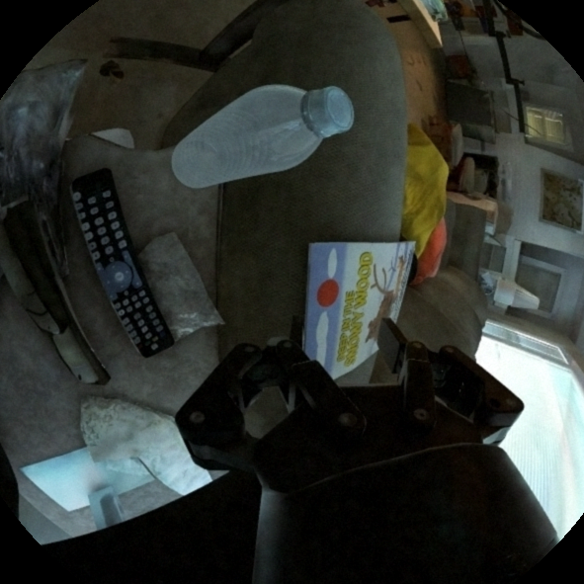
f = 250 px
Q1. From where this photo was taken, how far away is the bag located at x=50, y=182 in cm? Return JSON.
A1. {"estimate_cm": 12.4}

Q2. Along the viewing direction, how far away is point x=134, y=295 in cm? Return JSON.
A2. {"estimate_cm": 20.7}

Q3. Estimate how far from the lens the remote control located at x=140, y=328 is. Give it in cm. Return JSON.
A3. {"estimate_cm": 21.9}

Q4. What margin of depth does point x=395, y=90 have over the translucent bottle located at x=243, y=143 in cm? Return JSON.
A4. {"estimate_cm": 9.0}

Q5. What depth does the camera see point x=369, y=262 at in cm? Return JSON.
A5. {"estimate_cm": 23.9}

